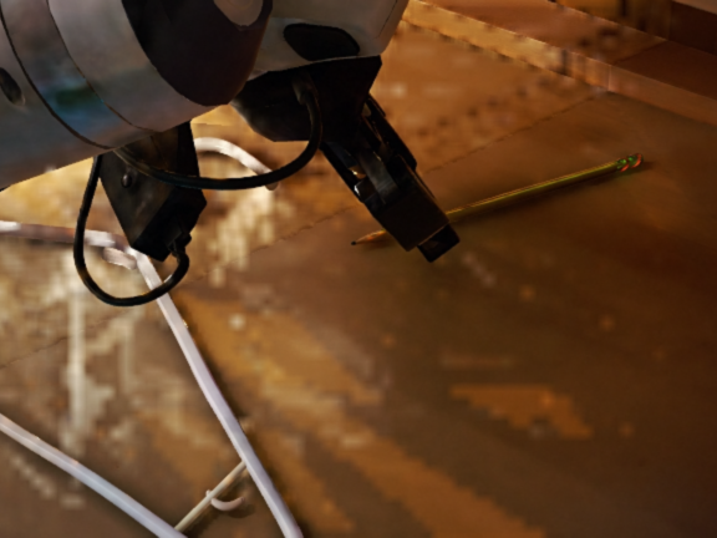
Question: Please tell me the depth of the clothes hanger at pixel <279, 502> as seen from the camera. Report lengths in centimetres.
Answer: Looks like 68.5 centimeters.

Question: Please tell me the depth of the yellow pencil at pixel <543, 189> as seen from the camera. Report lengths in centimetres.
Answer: Looks like 84.1 centimeters.

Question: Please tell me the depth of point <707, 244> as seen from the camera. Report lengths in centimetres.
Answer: Looks like 80.9 centimeters.

